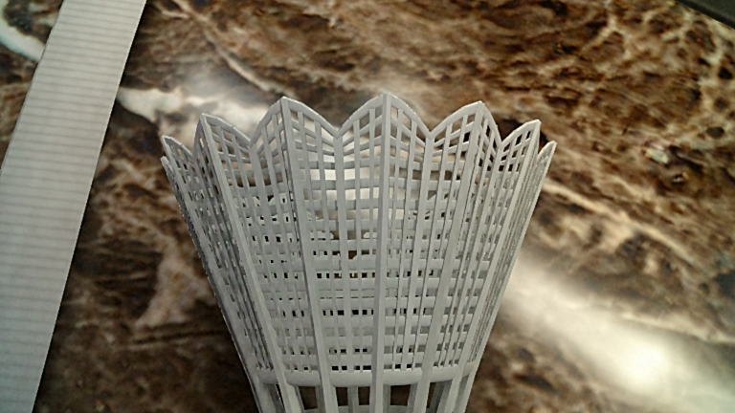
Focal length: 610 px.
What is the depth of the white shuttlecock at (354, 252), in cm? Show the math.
Actual size ≈ 4.7 cm
Edge pixels: (198, 252), (518, 252)
Apparent size = 518 − 198 = 320 px
Distance = focal length × actual size / apparent size = 610 × 4.7 / 320 = 9.0 cm
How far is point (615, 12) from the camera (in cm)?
15.1
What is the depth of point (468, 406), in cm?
11.4
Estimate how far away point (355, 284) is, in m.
0.08
